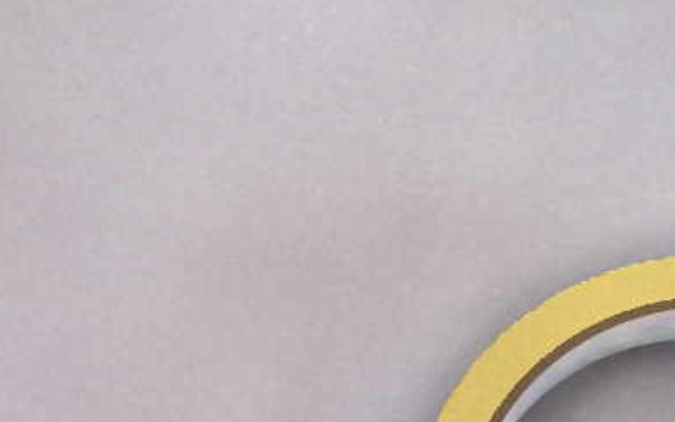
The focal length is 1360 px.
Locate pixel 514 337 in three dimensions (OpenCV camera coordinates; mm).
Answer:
(27, 19, 205)

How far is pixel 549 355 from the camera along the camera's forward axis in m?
0.204

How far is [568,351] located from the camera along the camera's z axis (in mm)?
204

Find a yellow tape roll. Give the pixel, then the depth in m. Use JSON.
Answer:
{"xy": [542, 344], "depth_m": 0.205}

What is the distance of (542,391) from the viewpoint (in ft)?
0.724

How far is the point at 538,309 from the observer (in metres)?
0.206

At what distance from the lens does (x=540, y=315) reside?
0.676 feet

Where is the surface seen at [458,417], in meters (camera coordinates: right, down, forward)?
(0.018, 0.031, 0.202)

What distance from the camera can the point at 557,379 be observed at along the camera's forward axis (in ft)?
0.728

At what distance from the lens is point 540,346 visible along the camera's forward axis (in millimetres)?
205

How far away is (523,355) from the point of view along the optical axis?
8.05 inches
